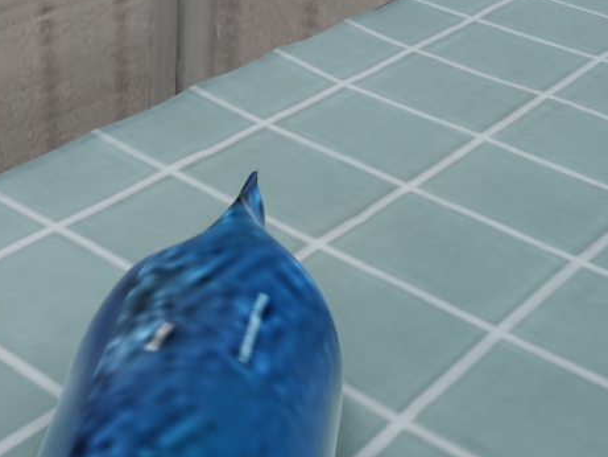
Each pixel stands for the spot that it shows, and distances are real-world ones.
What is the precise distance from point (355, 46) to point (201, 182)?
105mm

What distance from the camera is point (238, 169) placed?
0.914 ft

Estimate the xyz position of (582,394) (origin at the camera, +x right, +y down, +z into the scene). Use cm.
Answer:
(5.4, 3.2, 21.6)

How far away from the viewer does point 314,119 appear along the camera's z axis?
30.8cm

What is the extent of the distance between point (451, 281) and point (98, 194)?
86 millimetres

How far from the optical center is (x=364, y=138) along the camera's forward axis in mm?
301

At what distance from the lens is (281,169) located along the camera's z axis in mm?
281

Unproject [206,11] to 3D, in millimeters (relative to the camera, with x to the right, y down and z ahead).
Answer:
(-69, -152, 764)

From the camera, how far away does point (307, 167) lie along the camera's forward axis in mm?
283

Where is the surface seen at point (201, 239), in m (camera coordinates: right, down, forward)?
(-0.017, 0.002, 0.174)

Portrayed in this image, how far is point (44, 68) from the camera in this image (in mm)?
668

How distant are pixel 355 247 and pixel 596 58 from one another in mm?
149

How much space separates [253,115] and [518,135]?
74 mm

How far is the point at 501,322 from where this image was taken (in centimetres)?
23.4

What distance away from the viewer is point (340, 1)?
774 millimetres

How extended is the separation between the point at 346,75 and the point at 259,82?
0.028 meters

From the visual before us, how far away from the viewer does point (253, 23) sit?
775 millimetres
